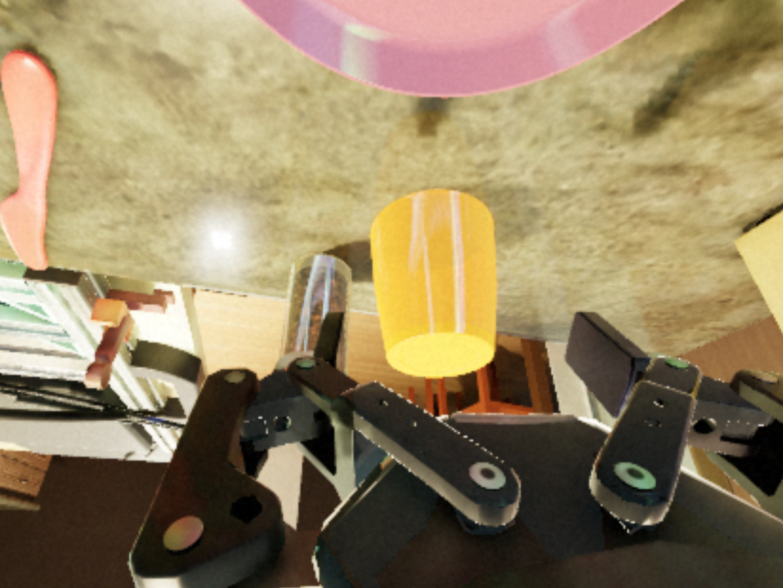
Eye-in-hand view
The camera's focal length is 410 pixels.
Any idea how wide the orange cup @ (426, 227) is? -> 6.4 centimetres
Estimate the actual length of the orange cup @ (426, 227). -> 10.3 centimetres
